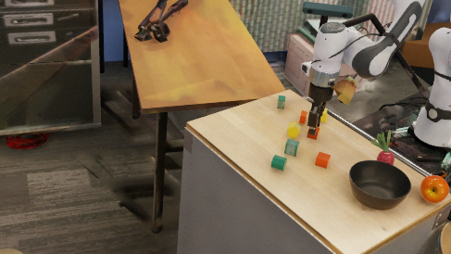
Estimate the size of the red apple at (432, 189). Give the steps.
True size: about 7.6 cm
Endpoints: (420, 189), (449, 189)
Size in pixels = 449 - 420 = 29 px
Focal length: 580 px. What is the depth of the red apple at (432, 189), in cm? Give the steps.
Depth = focal length * true size / size in pixels = 580 * 7.6 / 29 = 152.0 cm
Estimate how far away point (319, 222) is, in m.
1.512
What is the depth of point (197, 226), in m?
1.969
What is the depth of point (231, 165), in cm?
171.0
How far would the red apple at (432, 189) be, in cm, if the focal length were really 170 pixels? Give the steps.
Depth = focal length * true size / size in pixels = 170 * 7.6 / 29 = 44.6 cm
